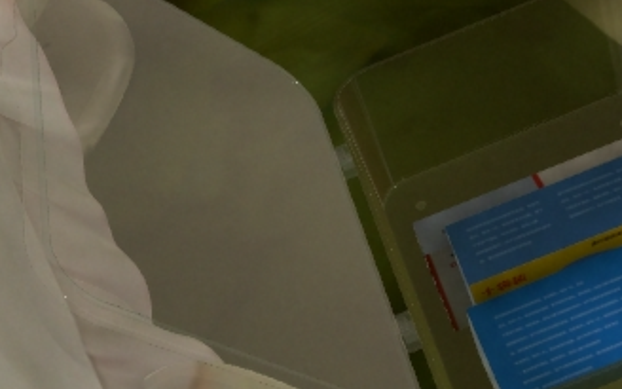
[request] Okay, point (255, 27) versus point (171, 359): which one's closer to the camera?
A: point (171, 359) B: point (255, 27)
[reply] A
[request] From the camera, how far is point (439, 257)?
A: 0.827 metres B: 0.520 metres
[reply] B
[request] Depth reading at point (63, 327)?
A: 0.459 metres B: 1.775 metres C: 0.902 metres
[reply] A
[request] So how far is point (27, 296) from point (255, 27)?
A: 0.600 metres B: 0.952 metres C: 1.510 metres D: 0.379 metres
[reply] D
